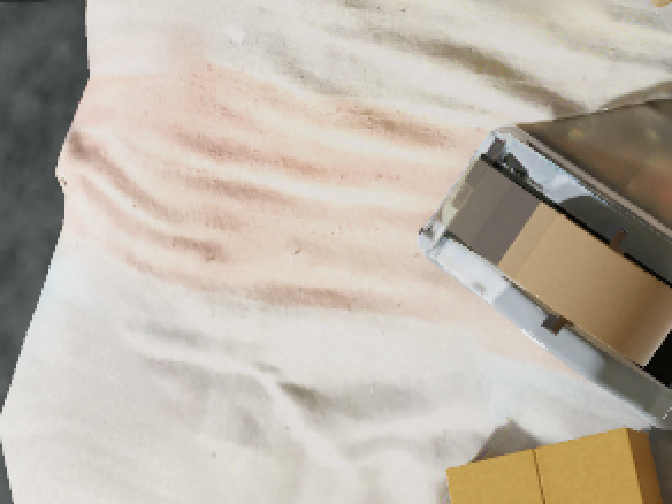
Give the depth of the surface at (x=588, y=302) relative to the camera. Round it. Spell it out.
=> ninety centimetres
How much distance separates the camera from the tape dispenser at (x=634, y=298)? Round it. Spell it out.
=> ninety centimetres
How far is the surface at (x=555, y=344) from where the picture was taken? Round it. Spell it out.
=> ninety-three centimetres
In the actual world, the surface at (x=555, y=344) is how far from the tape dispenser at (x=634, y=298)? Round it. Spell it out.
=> six centimetres
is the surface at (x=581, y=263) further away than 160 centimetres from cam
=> nope
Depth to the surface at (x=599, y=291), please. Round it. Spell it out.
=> ninety centimetres
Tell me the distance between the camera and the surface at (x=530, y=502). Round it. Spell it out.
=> ninety-seven centimetres
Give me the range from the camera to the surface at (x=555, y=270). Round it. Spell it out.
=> ninety-one centimetres
